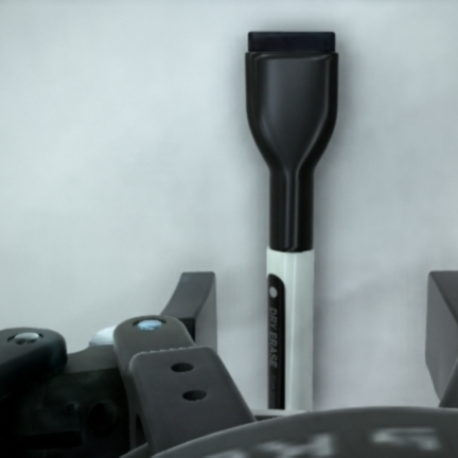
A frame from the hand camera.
Operator: What's the forward offset of point [126, 32] from the fingertips along the tool axis? Tell me briefly.
Robot: Approx. 0.4 inches.
Operator: What movement along the gripper's own three axes takes its tips to point [80, 82]? Reply in plain English.
Robot: About 2.1 inches to the left, 2.0 inches up and 0.4 inches forward.
Operator: Estimate how far point [126, 32] sits to the left or right of the gripper tips. Tell me briefly.
Robot: Something like 1.7 inches to the left.
